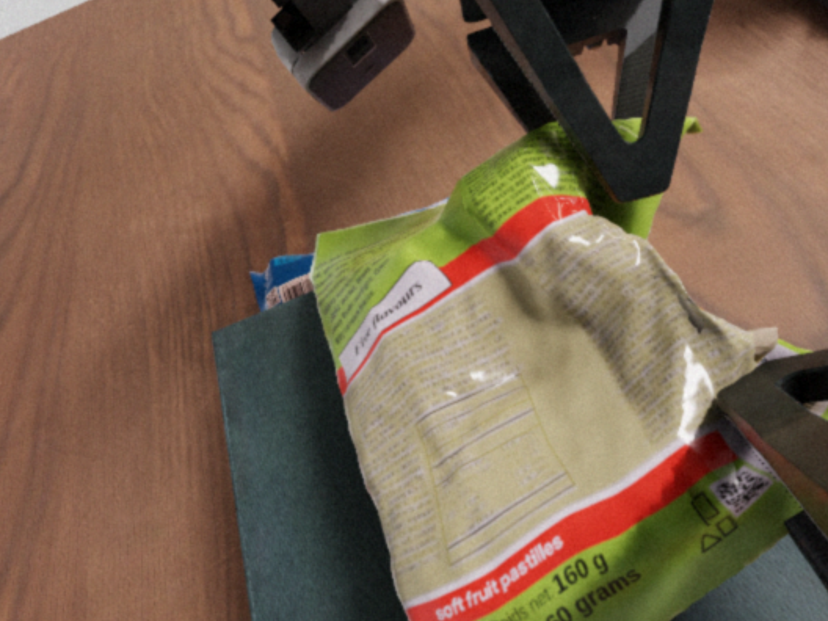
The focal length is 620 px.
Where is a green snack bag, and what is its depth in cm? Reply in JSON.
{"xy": [527, 466], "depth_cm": 16.0}
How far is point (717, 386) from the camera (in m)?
0.149
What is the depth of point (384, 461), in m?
0.180
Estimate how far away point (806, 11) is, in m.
0.434
